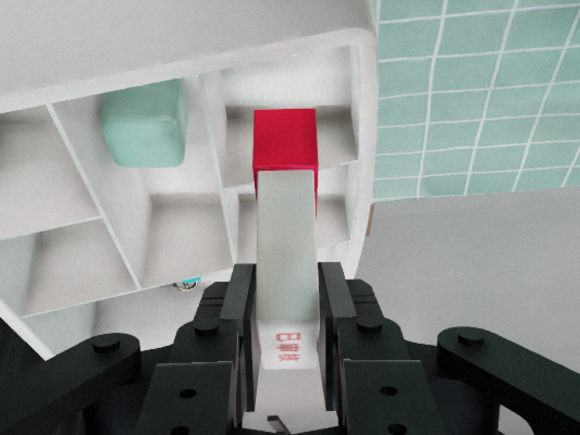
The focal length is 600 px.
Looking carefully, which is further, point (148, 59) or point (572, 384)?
point (148, 59)

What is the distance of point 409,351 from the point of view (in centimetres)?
11.7

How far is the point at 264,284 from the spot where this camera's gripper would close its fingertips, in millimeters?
16

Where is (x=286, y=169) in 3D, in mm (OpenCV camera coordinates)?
(-1, -13, 159)

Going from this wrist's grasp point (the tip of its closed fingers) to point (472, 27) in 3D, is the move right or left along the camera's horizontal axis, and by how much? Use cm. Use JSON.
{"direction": "right", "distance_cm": 13.1}

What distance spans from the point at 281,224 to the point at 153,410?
0.245ft

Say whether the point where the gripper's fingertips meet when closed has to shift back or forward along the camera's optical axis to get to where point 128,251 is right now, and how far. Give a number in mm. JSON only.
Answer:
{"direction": "forward", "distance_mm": 83}

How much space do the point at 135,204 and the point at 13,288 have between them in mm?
60

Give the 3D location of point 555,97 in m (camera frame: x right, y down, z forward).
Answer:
(0.215, -0.098, 0.490)

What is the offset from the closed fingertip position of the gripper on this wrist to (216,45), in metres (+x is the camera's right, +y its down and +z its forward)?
(-0.020, -0.071, 0.009)

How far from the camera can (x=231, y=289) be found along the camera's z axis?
0.454ft

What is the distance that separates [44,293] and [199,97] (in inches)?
4.39

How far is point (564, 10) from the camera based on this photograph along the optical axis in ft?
1.366

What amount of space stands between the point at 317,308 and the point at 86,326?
0.229m

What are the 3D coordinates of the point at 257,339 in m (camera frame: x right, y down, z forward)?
(-0.008, 0.029, 0.142)

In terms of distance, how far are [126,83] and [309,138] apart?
0.170 ft

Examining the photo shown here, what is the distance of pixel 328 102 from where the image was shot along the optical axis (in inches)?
8.90

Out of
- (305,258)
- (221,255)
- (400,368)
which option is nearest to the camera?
(400,368)

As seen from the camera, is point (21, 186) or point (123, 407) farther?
point (21, 186)

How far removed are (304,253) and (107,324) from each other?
22.9 centimetres

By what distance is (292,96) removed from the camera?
223mm

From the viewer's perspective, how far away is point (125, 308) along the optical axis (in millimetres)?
346

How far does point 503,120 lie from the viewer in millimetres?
511

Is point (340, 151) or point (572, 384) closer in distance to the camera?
point (572, 384)

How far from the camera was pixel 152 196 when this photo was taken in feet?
0.902

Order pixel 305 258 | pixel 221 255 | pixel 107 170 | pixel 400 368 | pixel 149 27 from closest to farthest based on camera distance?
pixel 400 368, pixel 305 258, pixel 149 27, pixel 107 170, pixel 221 255

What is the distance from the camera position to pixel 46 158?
22.3 centimetres
